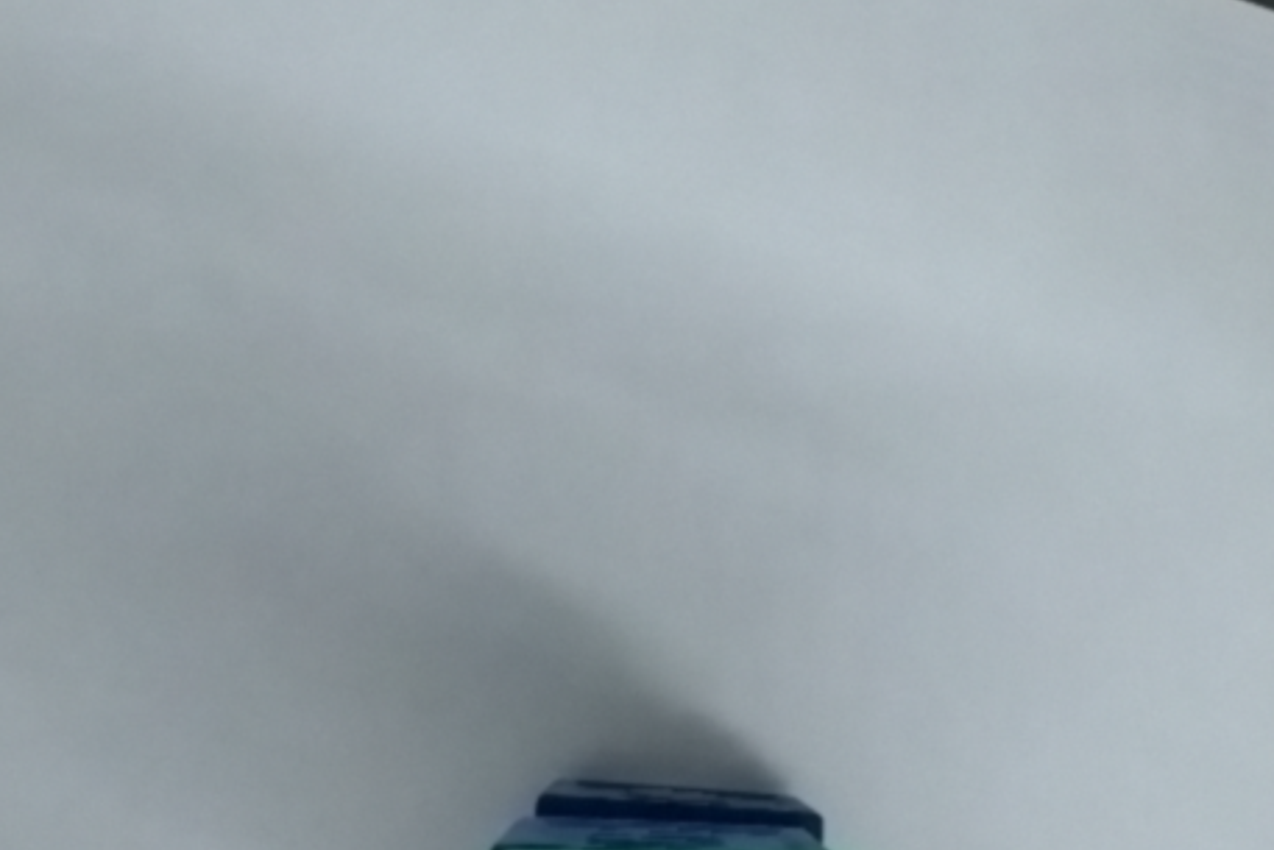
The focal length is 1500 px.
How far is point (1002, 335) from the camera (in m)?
0.364
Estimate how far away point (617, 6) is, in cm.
38.6
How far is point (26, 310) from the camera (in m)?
0.358
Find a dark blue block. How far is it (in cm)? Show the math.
Pixel: (664, 809)
Edge pixels: (541, 793), (822, 821)
Apparent size = √((822 − 541)² + (821 − 793)²) = 282 px
Physical size ≈ 5.3 cm
Depth = focal length × physical size / apparent size = 1500 × 5.3 / 282 = 28.2 cm
